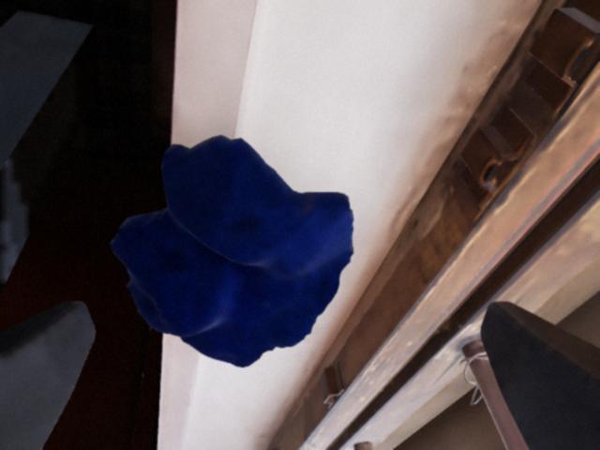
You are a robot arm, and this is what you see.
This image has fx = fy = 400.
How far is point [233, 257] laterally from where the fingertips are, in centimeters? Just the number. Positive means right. -2.0
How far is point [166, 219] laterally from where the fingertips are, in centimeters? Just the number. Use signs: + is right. -4.7
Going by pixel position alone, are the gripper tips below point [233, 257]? yes
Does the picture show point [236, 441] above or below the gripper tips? below
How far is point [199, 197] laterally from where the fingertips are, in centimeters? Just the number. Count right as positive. -3.1
